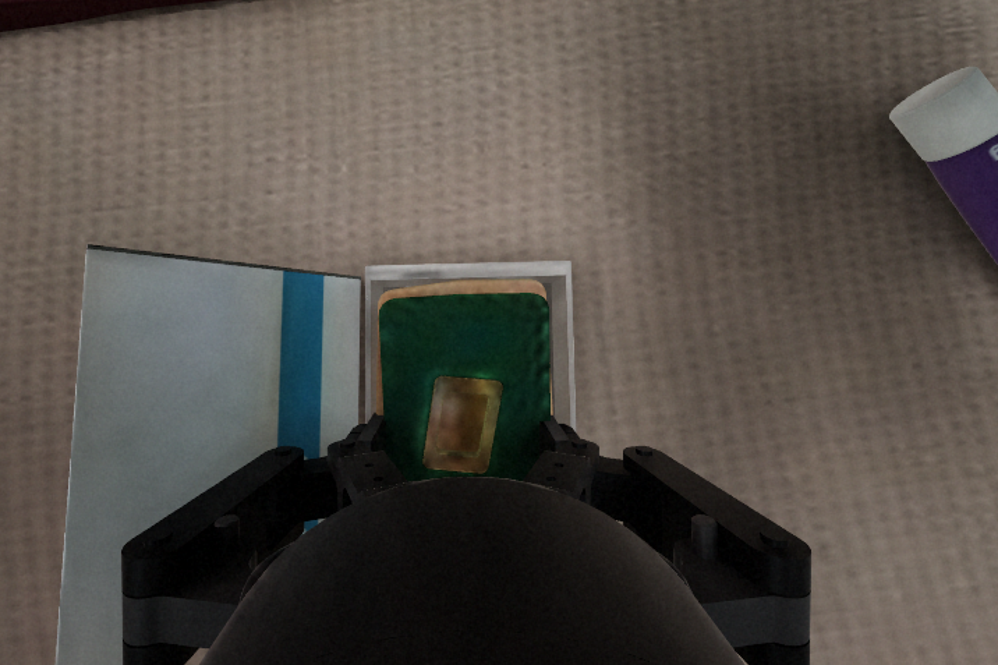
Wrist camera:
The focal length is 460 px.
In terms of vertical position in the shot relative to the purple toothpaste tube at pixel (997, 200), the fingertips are further down.
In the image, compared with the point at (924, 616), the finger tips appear higher.
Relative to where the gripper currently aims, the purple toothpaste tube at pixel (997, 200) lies 25.3 centimetres to the right and 10.2 centimetres up.
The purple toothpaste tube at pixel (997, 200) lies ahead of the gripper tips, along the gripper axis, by 3.2 centimetres.
